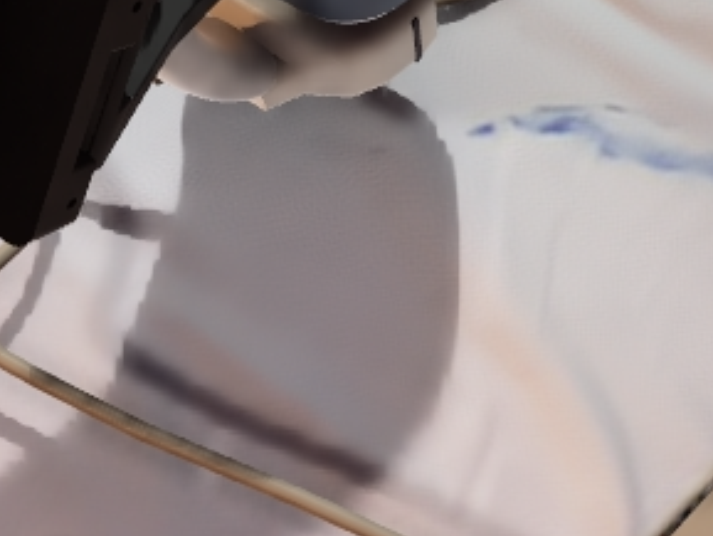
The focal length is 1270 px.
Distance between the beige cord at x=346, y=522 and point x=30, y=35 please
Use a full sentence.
Measured point to point, the beige cord at x=346, y=522 and point x=30, y=35 are 17.7 centimetres apart.
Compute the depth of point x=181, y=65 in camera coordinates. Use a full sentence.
The z-distance from the camera to point x=181, y=65 is 33.4 centimetres.
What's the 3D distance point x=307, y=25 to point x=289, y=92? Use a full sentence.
The segment joining point x=307, y=25 and point x=289, y=92 has a length of 2.7 centimetres.
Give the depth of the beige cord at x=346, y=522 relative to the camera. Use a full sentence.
The range from the camera to the beige cord at x=346, y=522 is 35.4 centimetres.
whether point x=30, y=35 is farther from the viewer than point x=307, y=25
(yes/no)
No
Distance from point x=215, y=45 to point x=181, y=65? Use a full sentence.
The distance from point x=181, y=65 to point x=215, y=45 is 2.8 centimetres.
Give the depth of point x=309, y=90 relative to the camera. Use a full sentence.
The range from the camera to point x=309, y=90 is 40.1 centimetres.
